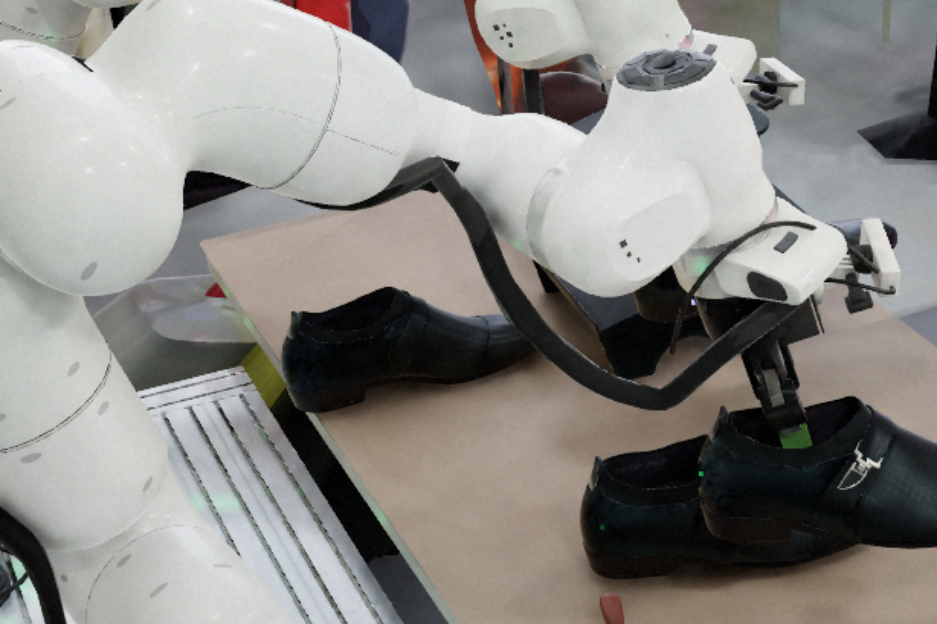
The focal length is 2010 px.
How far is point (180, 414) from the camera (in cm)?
227.2
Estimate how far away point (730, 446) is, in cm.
152.4
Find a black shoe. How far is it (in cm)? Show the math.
Position in the image: (312, 366)
Endpoints: (393, 287), (413, 381)
Size in the image = sqrt((413 - 393)^2 + (381 - 287)^2) = 96 px
Actual size: about 10.0 cm
Distance from the camera = focal length * actual size / size in the image = 2010 * 10.0 / 96 = 209.4 cm
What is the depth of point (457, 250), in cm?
229.6
